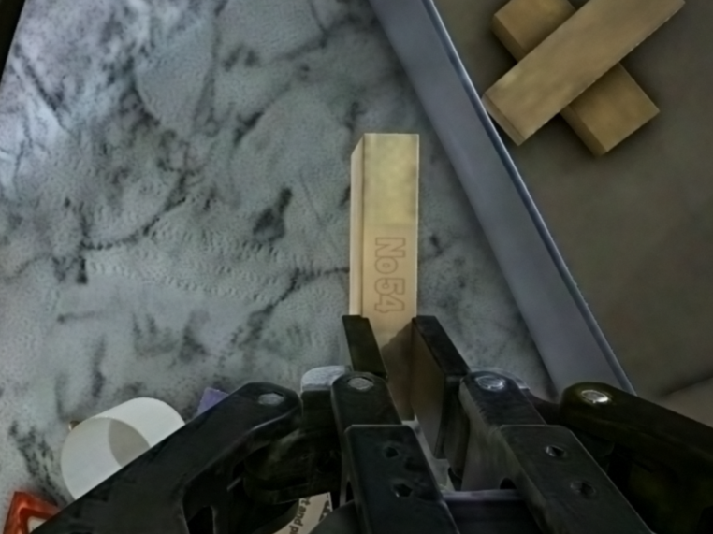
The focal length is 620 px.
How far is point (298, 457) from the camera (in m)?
0.120
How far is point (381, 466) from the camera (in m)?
0.092
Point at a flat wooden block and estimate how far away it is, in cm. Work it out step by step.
Location: (570, 74)
Opposite edges: (559, 26), (602, 75)
Size in pixels = √((602 − 559)² + (75 − 26)²) = 65 px
True size ≈ 2.6 cm
Distance from the camera = focal length × true size ÷ size in pixels = 620 × 2.6 ÷ 65 = 24.8 cm
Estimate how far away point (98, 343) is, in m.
0.329
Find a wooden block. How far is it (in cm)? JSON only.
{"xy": [391, 305], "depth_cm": 16.4}
